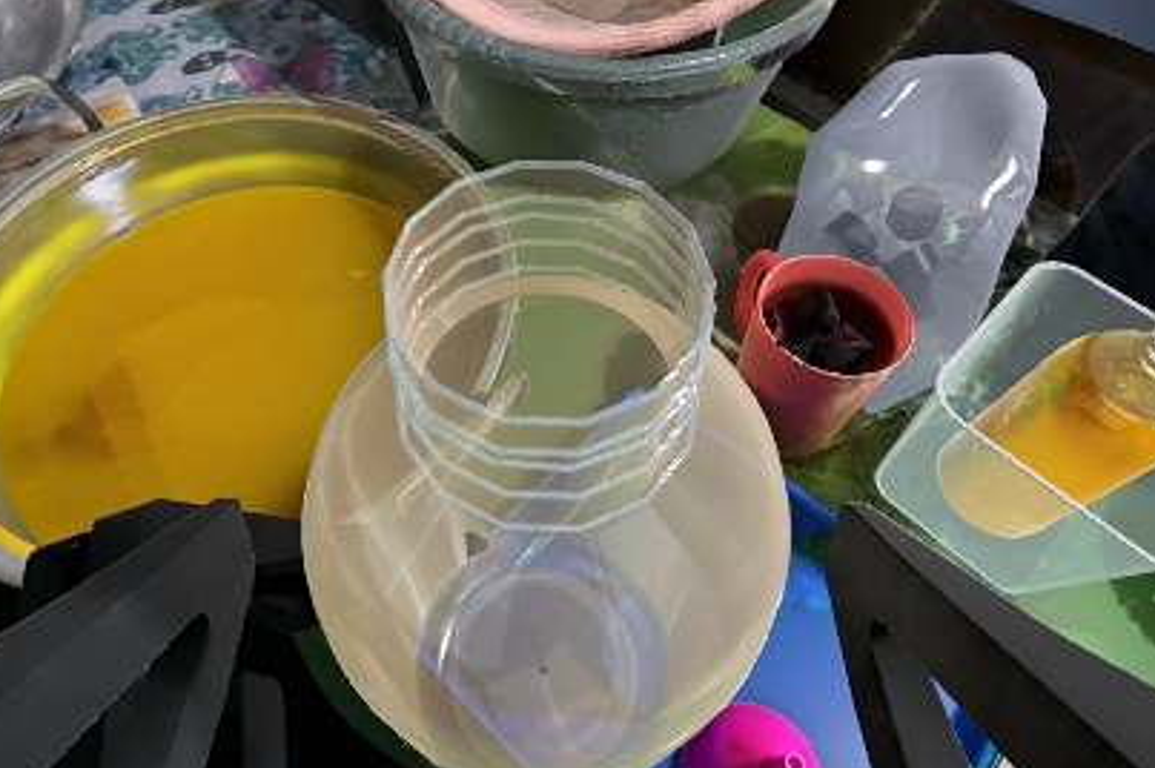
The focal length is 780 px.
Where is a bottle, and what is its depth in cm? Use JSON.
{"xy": [451, 534], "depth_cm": 7.3}
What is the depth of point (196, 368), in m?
0.403
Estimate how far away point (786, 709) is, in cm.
38.1
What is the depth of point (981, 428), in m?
0.407
